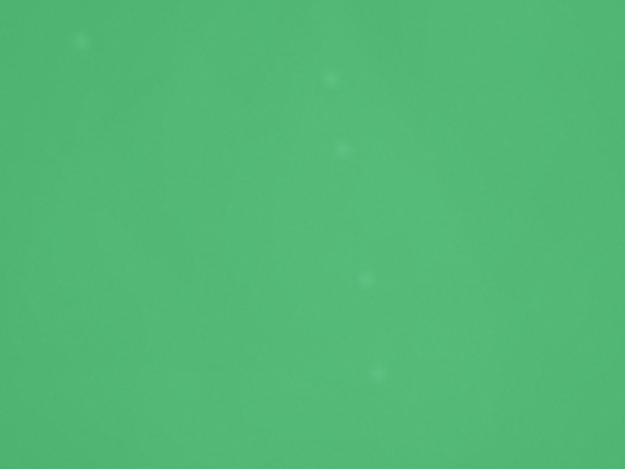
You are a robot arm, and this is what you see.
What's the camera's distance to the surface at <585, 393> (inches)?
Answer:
1.3
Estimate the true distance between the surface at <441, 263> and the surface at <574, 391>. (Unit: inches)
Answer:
0.2
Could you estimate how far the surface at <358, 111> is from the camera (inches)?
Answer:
1.3
